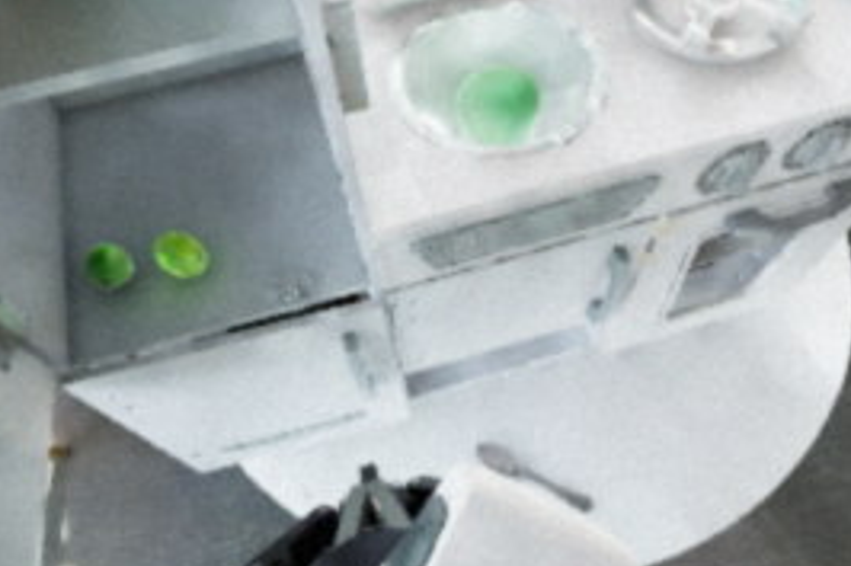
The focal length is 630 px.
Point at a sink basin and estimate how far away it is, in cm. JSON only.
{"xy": [427, 71], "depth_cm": 52.1}
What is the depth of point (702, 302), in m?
0.758
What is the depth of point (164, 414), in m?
0.574
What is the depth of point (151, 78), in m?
0.597
